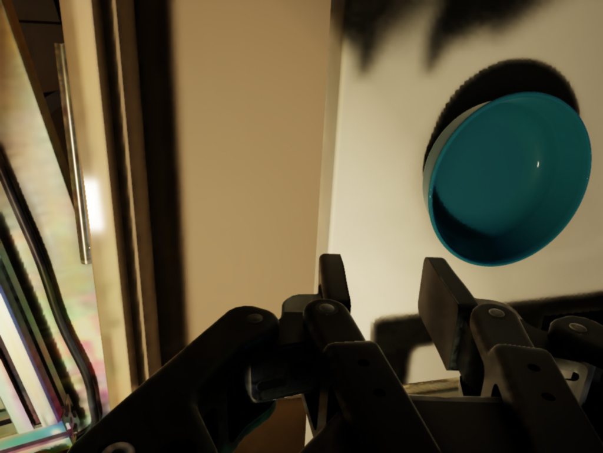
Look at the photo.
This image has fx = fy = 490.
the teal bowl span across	12 cm
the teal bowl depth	36 cm
